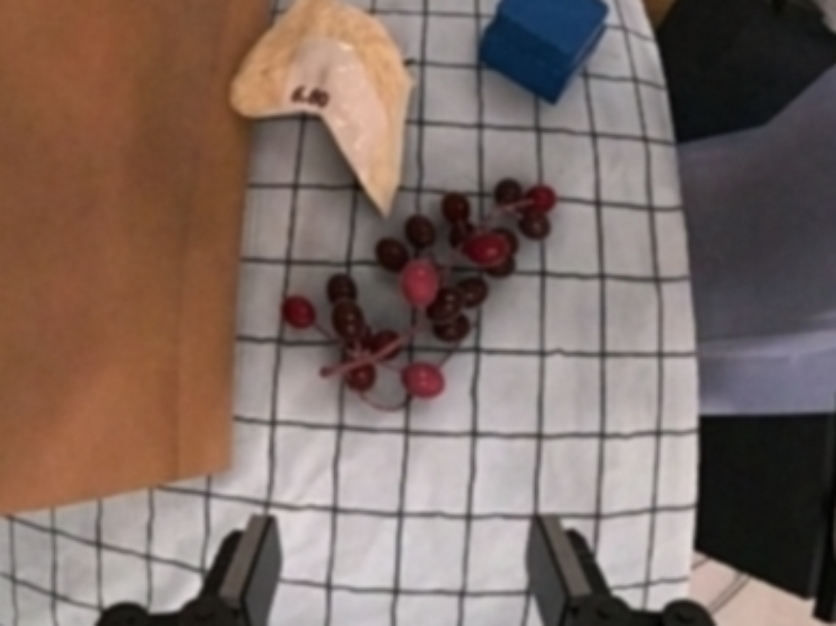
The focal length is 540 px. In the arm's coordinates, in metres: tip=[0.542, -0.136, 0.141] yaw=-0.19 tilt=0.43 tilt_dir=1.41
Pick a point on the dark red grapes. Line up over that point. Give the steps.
Dark red grapes: pixel (501, 257)
Going straight down, the gripper lands at: (404, 474)
Error right in the picture ≈ 0.051 m
Error up in the picture ≈ 0.116 m
Picture right, in the arm's axes = (cos(yaw), sin(yaw)) = (cos(-0.19), sin(-0.19)) = (0.982, -0.189)
Picture up, in the arm's axes = (-sin(yaw), cos(yaw)) = (0.189, 0.982)
Move = error right × picture right + error up × picture up = 0.051 × (0.982, -0.189) + 0.116 × (0.189, 0.982) = (0.072, 0.104) m
New position = tip + move = (0.542, -0.136) + (0.072, 0.104) = (0.614, -0.032) m
Distance to move = √(0.072² + 0.104²) = 0.126 m
Lined up before the move (within 0.02 m)? 0.126 ≥ 0.02, so no
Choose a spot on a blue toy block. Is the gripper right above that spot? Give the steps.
Blue toy block: pixel (556, 30)
Going straight down, the gripper lands at: (404, 474)
Error right in the picture ≈ 0.091 m
Error up in the picture ≈ 0.251 m
Picture right, in the arm's axes = (cos(yaw), sin(yaw)) = (cos(-0.19), sin(-0.19)) = (0.982, -0.189)
Picture up, in the arm's axes = (-sin(yaw), cos(yaw)) = (0.189, 0.982)
Move = error right × picture right + error up × picture up = 0.091 × (0.982, -0.189) + 0.251 × (0.189, 0.982) = (0.137, 0.229) m
New position = tip + move = (0.542, -0.136) + (0.137, 0.229) = (0.679, 0.093) m
Distance to move = √(0.137² + 0.229²) = 0.267 m
Lined up (within 0.02 m)? 0.267 ≥ 0.02, so no
